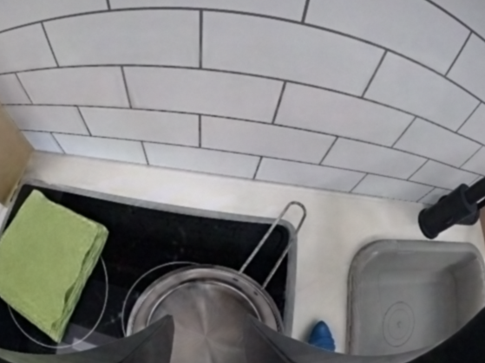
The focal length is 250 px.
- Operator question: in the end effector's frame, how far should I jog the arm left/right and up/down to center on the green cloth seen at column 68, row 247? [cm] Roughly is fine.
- 11 centimetres to the left, 1 centimetre down.
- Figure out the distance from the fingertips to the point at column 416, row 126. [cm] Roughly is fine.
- 18 centimetres.
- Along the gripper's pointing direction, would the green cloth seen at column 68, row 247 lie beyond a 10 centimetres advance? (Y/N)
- N.
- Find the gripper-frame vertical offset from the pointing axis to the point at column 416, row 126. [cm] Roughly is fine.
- It's 9 centimetres up.
